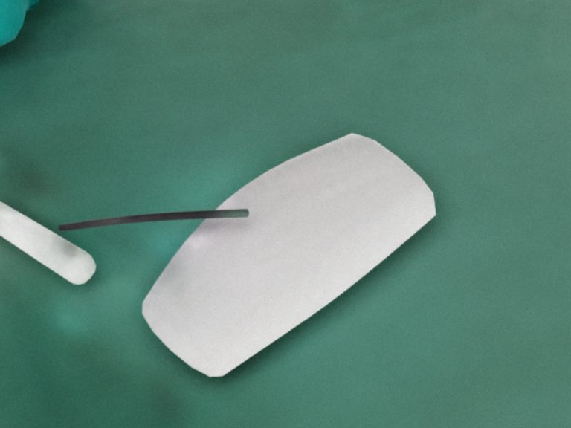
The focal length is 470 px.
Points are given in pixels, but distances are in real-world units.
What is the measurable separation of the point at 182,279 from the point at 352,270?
0.078 meters

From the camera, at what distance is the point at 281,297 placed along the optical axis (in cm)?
20.7

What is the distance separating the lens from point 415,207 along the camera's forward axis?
0.782 ft

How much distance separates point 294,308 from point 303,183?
0.216ft

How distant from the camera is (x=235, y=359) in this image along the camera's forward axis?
200mm

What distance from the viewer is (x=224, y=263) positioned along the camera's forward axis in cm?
21.4

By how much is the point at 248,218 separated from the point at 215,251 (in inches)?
0.90

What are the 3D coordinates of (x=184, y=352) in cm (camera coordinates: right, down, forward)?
(-4.3, 5.8, 19.9)

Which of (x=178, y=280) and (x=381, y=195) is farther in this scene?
(x=381, y=195)

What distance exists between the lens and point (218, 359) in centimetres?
19.7

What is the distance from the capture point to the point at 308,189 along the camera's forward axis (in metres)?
0.238

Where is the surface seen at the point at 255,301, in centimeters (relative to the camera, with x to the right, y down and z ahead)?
(-1.3, 3.8, 20.5)

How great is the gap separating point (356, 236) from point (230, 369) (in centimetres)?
8.3

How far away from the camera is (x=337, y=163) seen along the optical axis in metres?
0.251

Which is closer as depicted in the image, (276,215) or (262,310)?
(262,310)

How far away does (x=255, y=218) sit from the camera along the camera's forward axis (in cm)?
22.8

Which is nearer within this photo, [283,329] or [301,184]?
[283,329]
